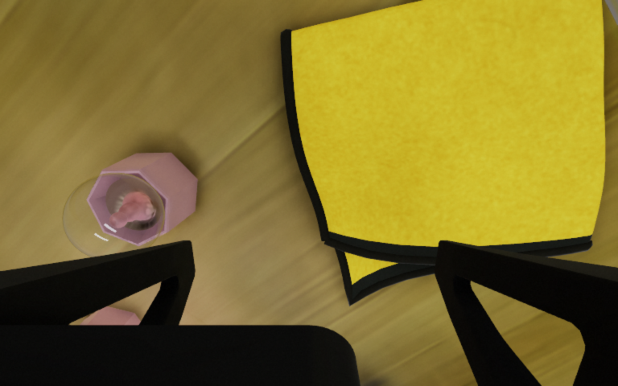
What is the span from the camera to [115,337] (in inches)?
1.47

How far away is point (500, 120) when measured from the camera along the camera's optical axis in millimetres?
165

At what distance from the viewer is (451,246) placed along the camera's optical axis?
0.11m

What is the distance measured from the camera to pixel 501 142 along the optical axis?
6.68 inches

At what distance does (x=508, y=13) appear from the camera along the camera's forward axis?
15.0 centimetres

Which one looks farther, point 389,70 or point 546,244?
point 546,244

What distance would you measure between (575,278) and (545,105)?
136 millimetres

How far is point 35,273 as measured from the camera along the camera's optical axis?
5.9cm

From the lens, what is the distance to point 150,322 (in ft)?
0.32

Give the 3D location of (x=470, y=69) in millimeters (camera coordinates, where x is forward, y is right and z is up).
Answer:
(158, 78, 60)

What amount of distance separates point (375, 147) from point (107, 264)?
13.6 centimetres

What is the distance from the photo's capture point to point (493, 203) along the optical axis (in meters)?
0.18

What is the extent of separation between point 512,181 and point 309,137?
113 millimetres

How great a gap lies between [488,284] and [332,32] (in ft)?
0.42

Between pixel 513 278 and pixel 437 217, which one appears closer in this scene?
pixel 513 278

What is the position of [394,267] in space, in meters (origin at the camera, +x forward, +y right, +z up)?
(0.205, 0.054, -0.047)

